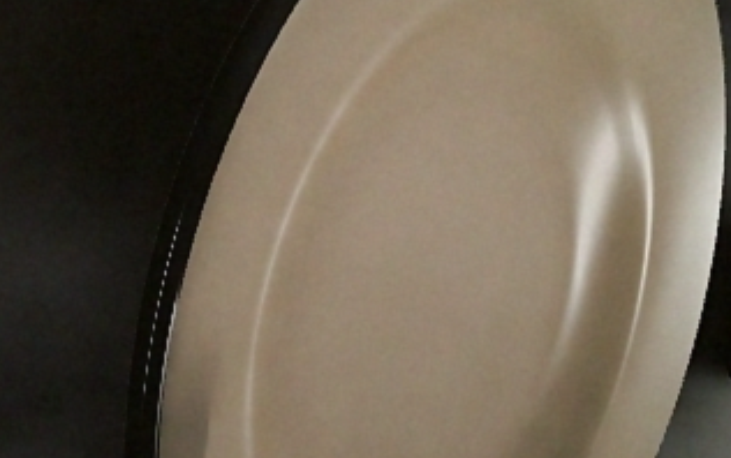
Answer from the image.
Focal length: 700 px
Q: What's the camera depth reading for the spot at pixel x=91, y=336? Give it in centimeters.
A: 14.7cm
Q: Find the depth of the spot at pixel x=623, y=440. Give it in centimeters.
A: 25.7cm
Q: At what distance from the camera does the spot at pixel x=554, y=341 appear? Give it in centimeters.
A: 24.7cm
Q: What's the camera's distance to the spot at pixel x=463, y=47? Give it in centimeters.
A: 17.7cm
